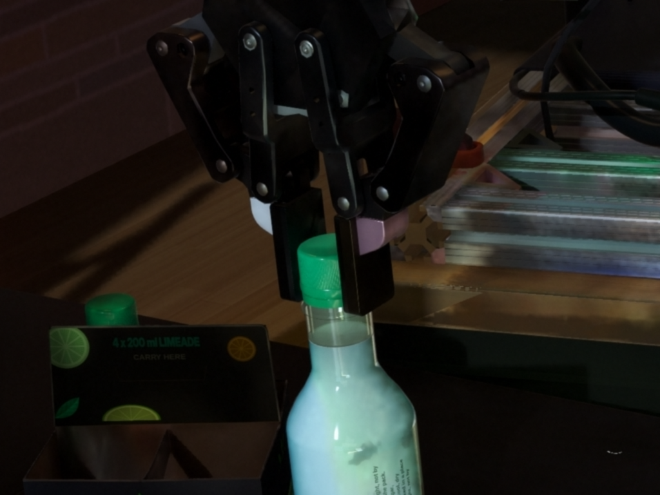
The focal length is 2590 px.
**checking depth order, the surface at [642, 98] or the surface at [238, 325] nearer the camera?**
the surface at [238, 325]

**Depth estimate for the surface at [470, 153], please.**
1.63 meters

**Please compare the surface at [159, 431] and the surface at [293, 385] and say which is nearer to the camera.**
the surface at [159, 431]

**I want to know how far the surface at [2, 324] is from the camera.**
1.69 meters

**Please report the distance between the lens and the surface at [330, 270].**
0.92 meters

**Now find how far the surface at [238, 325] is from the surface at [159, 431].**
0.07 meters

